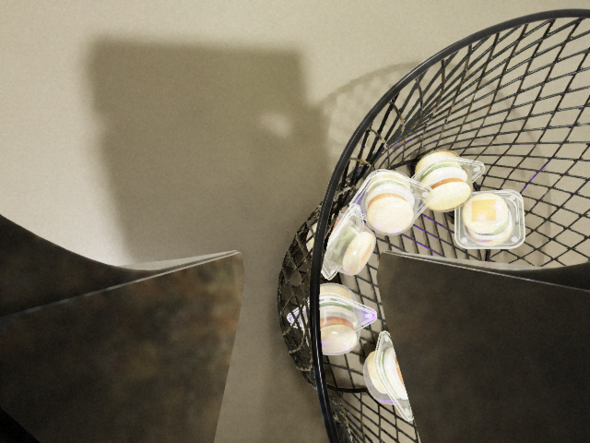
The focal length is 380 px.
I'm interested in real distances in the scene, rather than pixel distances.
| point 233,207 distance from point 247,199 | 8 millimeters. |
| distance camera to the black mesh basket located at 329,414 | 92 millimeters. |
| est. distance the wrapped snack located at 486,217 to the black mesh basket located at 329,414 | 160 millimeters. |
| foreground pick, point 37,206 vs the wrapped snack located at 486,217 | Point 37,206. |
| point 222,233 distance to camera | 194 millimeters. |
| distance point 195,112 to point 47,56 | 69 millimeters. |
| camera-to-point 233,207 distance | 196 millimeters. |
